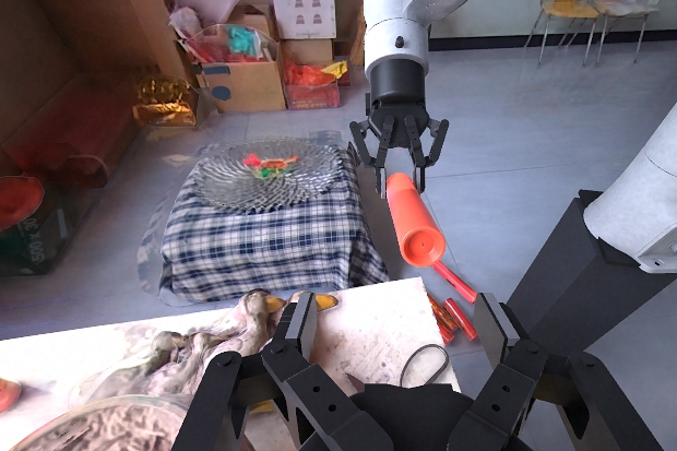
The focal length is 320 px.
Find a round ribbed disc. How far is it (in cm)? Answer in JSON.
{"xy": [271, 178], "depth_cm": 108.0}
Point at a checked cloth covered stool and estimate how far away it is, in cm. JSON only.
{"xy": [320, 237], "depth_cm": 91.0}
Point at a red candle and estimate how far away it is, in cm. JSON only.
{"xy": [415, 227], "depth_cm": 26.4}
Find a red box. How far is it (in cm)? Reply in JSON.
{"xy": [305, 94], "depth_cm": 188.7}
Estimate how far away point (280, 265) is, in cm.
94.1
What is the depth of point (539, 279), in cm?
71.3
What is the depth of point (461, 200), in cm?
137.3
